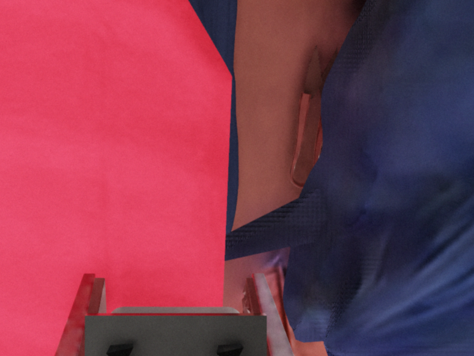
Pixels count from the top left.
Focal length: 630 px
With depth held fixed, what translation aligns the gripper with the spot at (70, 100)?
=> 3.2 cm left and 5.8 cm up, then it's aligned.
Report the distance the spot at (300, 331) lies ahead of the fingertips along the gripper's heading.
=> Estimated 21.7 cm.
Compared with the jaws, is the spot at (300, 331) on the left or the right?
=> It's right for the spot at (300, 331).
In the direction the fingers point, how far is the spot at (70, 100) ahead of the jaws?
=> I'd say 2.5 cm.
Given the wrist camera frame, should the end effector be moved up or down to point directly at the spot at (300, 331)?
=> Head down to aim at the spot at (300, 331).
